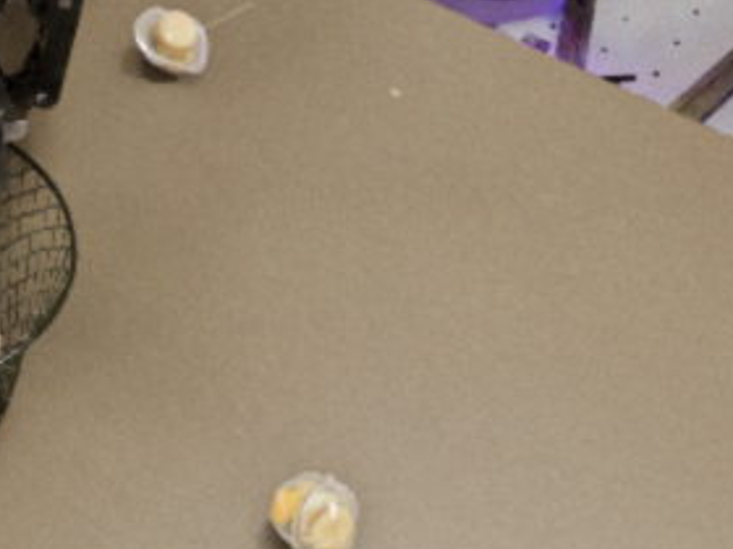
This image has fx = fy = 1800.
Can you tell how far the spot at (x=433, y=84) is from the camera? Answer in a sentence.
Looking through the camera, the spot at (x=433, y=84) is about 108.0 cm away.
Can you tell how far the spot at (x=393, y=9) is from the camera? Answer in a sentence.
Looking through the camera, the spot at (x=393, y=9) is about 111.8 cm away.
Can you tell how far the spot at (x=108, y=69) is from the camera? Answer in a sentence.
Looking through the camera, the spot at (x=108, y=69) is about 104.6 cm away.
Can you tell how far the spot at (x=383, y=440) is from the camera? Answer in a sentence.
Looking through the camera, the spot at (x=383, y=440) is about 90.7 cm away.
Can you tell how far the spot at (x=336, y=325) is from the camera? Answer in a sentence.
Looking through the camera, the spot at (x=336, y=325) is about 95.0 cm away.
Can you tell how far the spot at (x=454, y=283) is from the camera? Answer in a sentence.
Looking through the camera, the spot at (x=454, y=283) is about 98.2 cm away.
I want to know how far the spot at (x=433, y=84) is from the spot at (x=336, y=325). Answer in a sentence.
The distance from the spot at (x=433, y=84) to the spot at (x=336, y=325) is 19.9 cm.
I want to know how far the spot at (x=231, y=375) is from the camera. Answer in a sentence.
The distance between the lens and the spot at (x=231, y=375) is 91.8 cm.
